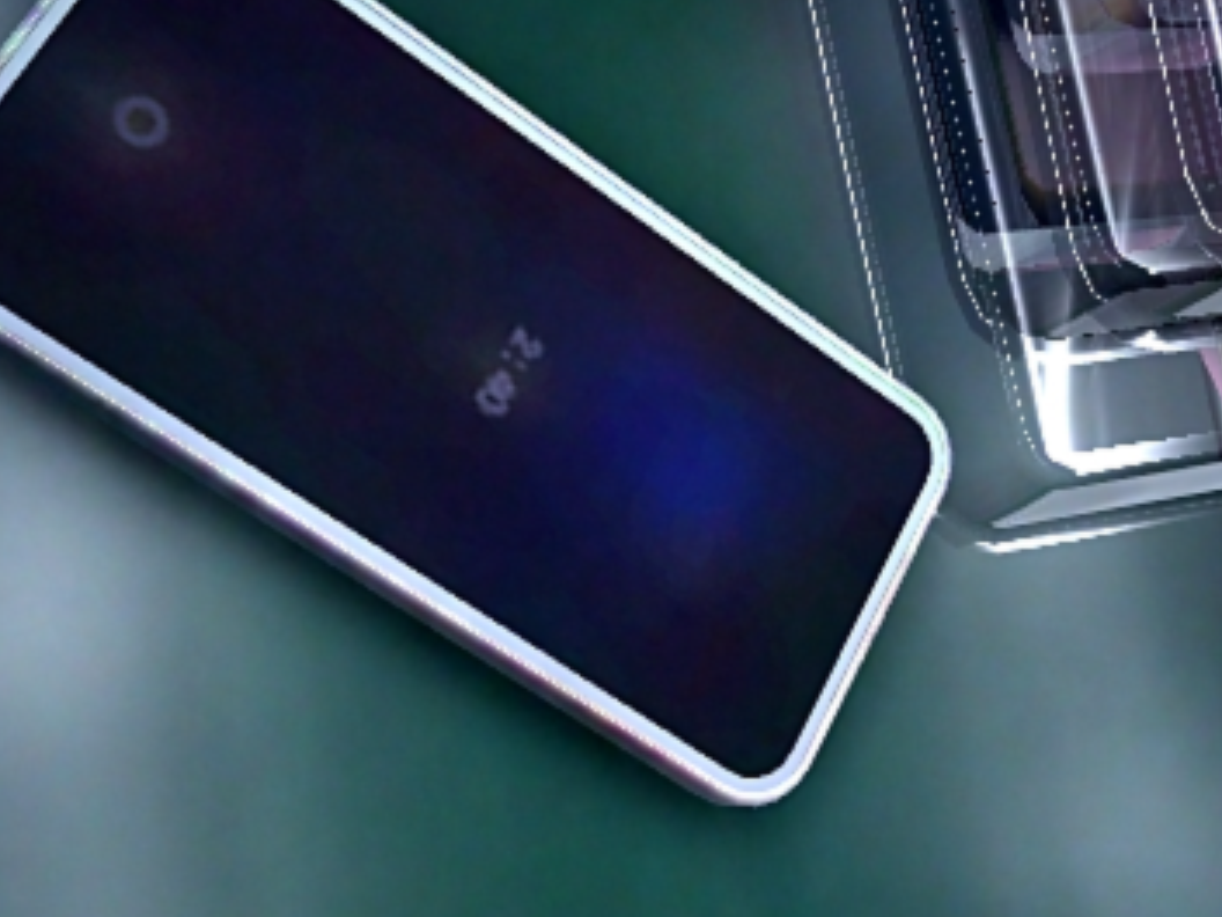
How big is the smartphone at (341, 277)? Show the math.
Real size ≈ 15.7 cm
Opposite edges: (0, 50), (874, 632)
Apparent size = sqrt((874 - 0)^2 + (632 - 50)^2) = 1050 px
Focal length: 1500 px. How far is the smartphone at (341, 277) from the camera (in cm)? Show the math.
Distance = focal length * real size / apparent size = 1500 * 15.7 / 1050 = 22.4 cm
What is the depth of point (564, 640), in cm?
22.5
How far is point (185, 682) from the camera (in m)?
0.218
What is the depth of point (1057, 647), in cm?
26.6
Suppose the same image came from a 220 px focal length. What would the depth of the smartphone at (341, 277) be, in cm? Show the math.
Distance = focal length * real size / apparent size = 220 * 15.7 / 1050 = 3.3 cm
